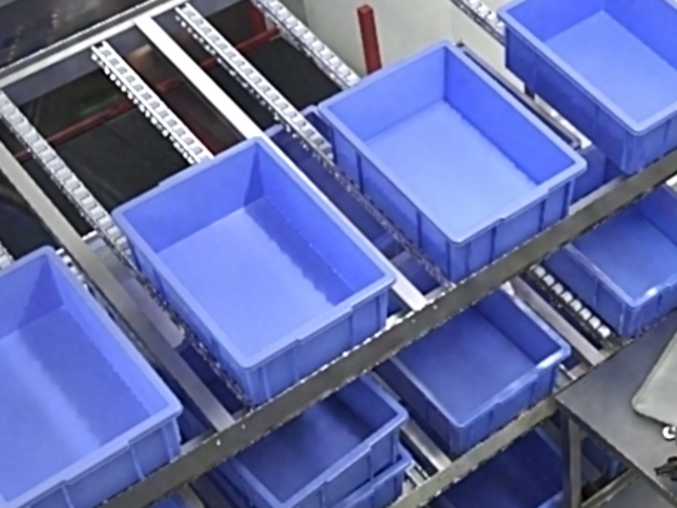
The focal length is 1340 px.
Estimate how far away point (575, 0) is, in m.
3.23
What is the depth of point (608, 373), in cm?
334.7
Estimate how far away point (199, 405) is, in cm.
262.1
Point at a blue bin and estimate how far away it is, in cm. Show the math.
Position in the image: (494, 182)
Edge pixels: (370, 74), (533, 236)
Span in the image = sqrt((533 - 370)**2 + (236 - 74)**2) = 230 px
Actual span ~ 50.9 cm
Depth = focal length * actual span / span in the image = 1340 * 50.9 / 230 = 296.5 cm
